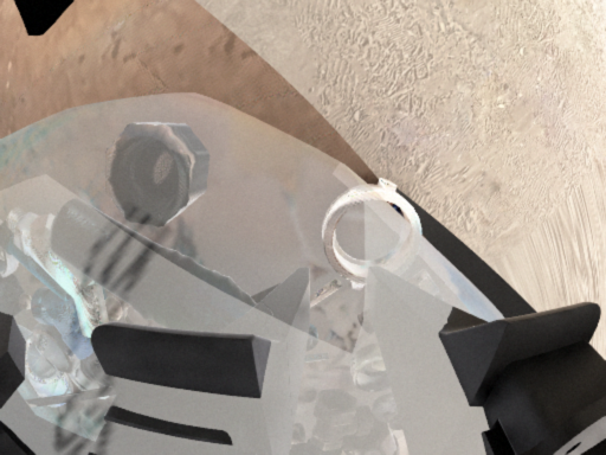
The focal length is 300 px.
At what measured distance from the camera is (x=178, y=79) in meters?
0.13

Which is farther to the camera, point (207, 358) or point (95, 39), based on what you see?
point (95, 39)

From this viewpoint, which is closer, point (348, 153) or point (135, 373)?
point (135, 373)

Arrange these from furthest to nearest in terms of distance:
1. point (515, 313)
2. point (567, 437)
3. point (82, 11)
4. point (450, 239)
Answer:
1. point (450, 239)
2. point (515, 313)
3. point (82, 11)
4. point (567, 437)

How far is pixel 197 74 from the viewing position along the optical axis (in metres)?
0.13

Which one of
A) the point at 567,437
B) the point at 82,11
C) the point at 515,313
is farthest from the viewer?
the point at 515,313

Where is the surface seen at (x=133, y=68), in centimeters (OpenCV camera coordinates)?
(-9.3, -8.7, 13.0)

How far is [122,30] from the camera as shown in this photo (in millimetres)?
121

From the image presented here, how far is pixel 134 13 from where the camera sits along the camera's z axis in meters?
0.12

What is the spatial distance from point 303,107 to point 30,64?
198mm

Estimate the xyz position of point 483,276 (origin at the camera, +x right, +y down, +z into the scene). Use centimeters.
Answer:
(26.9, 7.3, 38.7)

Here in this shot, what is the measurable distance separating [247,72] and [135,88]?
64mm

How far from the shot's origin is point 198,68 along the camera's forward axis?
131 mm

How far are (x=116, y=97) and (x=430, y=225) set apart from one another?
1.999 feet

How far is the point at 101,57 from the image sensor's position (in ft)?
0.41

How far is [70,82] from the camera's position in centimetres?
13.0

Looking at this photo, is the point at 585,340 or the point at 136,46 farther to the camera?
the point at 136,46

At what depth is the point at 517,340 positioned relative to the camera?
0.04m

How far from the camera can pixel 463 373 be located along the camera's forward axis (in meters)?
0.04

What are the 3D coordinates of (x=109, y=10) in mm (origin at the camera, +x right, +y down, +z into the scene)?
(-113, -127, 116)

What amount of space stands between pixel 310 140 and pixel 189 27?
0.09 meters

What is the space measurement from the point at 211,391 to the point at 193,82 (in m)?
0.14
